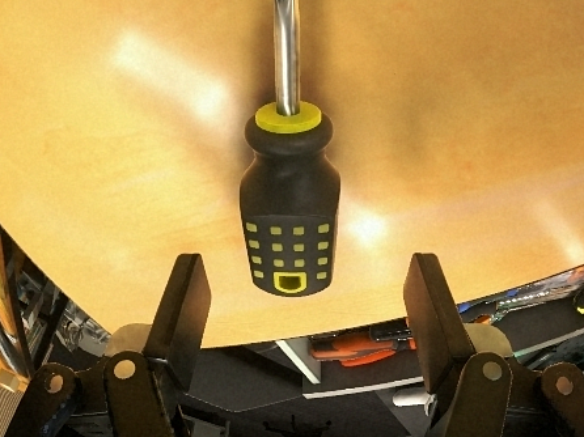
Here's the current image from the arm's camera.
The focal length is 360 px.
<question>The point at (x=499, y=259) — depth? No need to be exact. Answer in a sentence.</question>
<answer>The distance between the lens and the point at (x=499, y=259) is 0.15 m.</answer>
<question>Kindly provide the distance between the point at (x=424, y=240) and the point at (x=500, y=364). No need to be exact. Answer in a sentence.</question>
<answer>Measured in 3D, the distance from the point at (x=424, y=240) to the point at (x=500, y=364) is 0.08 m.</answer>
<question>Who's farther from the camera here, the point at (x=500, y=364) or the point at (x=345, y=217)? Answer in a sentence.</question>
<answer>Looking at the point at (x=500, y=364) and the point at (x=345, y=217), the one further back is the point at (x=345, y=217).</answer>
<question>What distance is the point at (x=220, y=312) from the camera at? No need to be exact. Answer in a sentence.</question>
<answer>In this image, the depth of the point at (x=220, y=312) is roughly 0.18 m.</answer>
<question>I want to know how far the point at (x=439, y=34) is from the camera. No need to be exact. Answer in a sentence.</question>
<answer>Seen from the camera, the point at (x=439, y=34) lies at a depth of 0.09 m.</answer>
